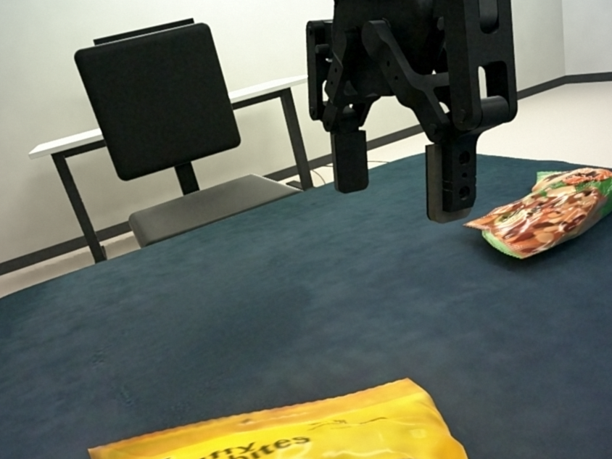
Quick one: depth of the green snack bag located at column 542, row 221 in centimeters? Format: JSON
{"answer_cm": 40.9}
The spot at pixel column 571, row 278 is it farther from camera than the office chair located at column 159, row 83? Format: JSON
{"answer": false}
Depth to the spot at pixel column 1, row 420, please. (Unit: centimeters) Format: JSON
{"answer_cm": 35.5}
Tell me: the spot at pixel column 444, row 257 or the spot at pixel column 383, row 433, which is nearer the camera? Format: JSON
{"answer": "spot at pixel column 383, row 433"}
how far away is the spot at pixel column 276, row 303 from the camera in this shot
(Unit: centimeters) Format: JSON
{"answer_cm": 43.1}
Judging from the image, how far is the spot at pixel column 444, row 257 from the green snack bag located at column 542, row 221 in centimeters? Format: JSON
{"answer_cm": 8.2}
Estimate the distance from the camera to the spot at pixel column 147, row 389. (Unit: centimeters) Format: JSON
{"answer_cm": 35.0}
In this picture, how far from the camera is the spot at pixel column 201, row 146 in centimeters? Format: JSON
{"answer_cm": 171.3}
